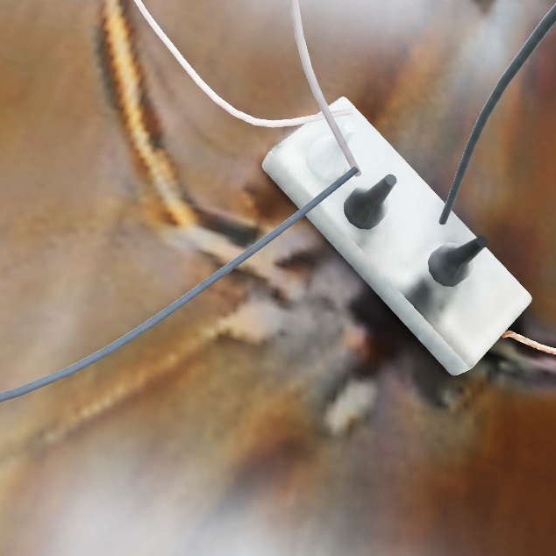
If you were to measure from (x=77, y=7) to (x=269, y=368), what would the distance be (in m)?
0.358

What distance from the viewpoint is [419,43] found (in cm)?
78.7

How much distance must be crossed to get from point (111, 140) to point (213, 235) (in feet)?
0.381

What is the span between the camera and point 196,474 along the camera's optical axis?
59.4 centimetres

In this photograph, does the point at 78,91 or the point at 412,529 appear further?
the point at 78,91

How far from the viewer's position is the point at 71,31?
0.683 metres

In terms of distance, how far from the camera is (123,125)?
2.190 ft

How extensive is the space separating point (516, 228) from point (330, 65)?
0.775 feet

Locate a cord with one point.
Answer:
[320, 117]

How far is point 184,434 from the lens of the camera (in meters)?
0.600

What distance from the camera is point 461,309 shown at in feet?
2.165

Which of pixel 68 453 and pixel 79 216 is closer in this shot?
pixel 68 453

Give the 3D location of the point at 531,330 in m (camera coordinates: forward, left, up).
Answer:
(0.712, -0.228, -0.047)

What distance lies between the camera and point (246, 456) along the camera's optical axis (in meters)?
0.608

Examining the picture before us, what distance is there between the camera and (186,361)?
24.33 inches

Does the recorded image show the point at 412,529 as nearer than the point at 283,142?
Yes

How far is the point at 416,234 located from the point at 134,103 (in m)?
0.265

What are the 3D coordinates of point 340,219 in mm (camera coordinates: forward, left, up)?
(656, -52, 49)
